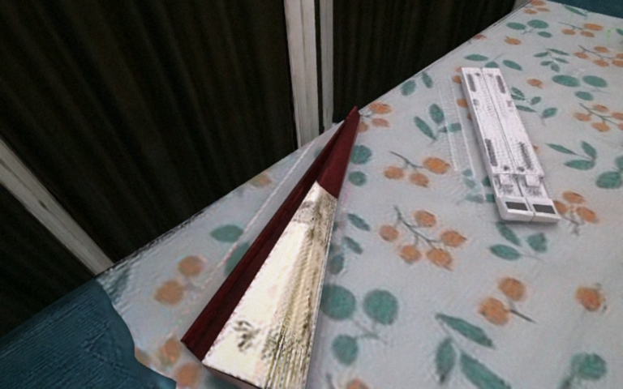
width across the long white bar = 60 millimeters
